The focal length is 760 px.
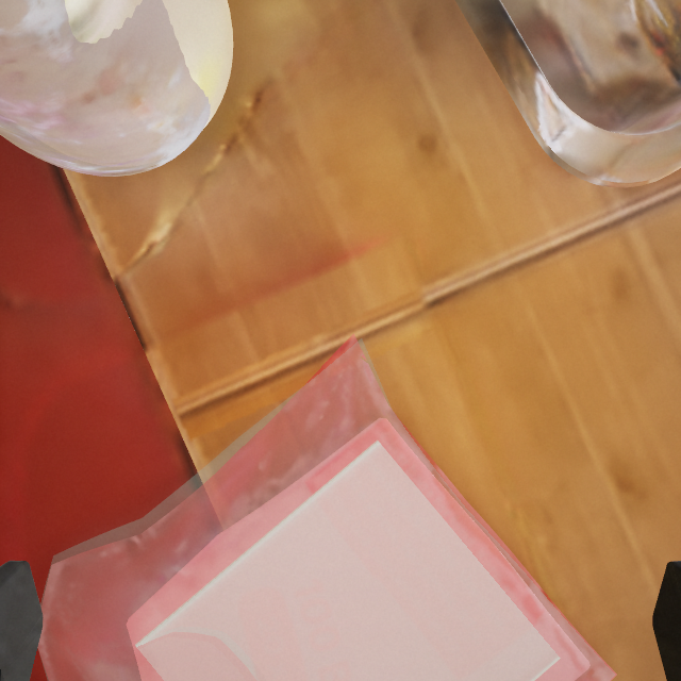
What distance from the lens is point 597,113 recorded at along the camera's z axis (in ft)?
1.023

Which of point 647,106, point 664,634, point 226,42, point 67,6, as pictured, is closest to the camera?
point 664,634

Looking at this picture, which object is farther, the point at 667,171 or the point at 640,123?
the point at 640,123

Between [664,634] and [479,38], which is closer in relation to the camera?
[664,634]

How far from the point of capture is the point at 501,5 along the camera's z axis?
0.257 metres

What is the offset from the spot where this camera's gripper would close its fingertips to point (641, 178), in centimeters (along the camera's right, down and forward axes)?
(10.0, -9.4, 13.5)

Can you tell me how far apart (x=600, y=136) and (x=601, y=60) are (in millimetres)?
77

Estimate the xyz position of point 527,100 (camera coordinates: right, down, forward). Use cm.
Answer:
(6.3, -8.1, 25.6)

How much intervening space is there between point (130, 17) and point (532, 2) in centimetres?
19.0

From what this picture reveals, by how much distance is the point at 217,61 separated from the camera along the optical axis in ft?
0.898

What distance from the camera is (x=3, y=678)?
0.109 metres

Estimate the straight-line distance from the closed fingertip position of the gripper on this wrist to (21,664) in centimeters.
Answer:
5.1

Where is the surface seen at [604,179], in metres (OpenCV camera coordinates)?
(0.089, -0.054, 0.256)

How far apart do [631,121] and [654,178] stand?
60 millimetres

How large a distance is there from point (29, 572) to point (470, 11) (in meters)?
0.224

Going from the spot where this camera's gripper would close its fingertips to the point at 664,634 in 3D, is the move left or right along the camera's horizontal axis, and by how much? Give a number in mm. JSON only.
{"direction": "right", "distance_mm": 50}

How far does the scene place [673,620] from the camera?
116 millimetres

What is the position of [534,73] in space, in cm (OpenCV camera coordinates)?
(6.5, -9.0, 25.6)

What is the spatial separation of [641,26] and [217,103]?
17.7cm

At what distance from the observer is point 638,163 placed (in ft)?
0.836

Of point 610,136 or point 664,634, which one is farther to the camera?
point 610,136

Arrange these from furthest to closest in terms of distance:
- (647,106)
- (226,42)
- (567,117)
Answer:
(647,106) > (226,42) > (567,117)

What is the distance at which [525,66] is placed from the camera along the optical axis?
0.256 metres

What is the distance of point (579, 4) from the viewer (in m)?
0.313

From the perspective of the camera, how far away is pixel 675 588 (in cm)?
11.5

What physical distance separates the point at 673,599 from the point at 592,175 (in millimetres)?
173
